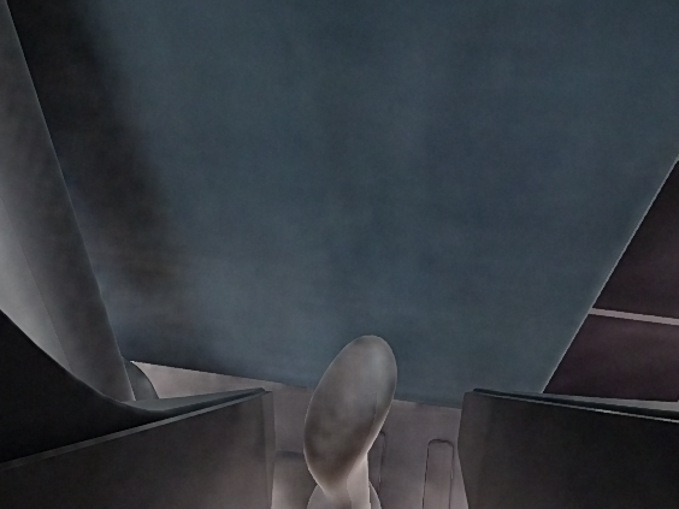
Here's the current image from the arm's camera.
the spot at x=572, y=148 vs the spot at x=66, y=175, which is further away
The spot at x=66, y=175.
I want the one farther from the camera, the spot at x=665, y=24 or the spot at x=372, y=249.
The spot at x=372, y=249.
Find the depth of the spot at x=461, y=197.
10.9 centimeters.
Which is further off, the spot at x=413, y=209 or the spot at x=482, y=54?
The spot at x=413, y=209.
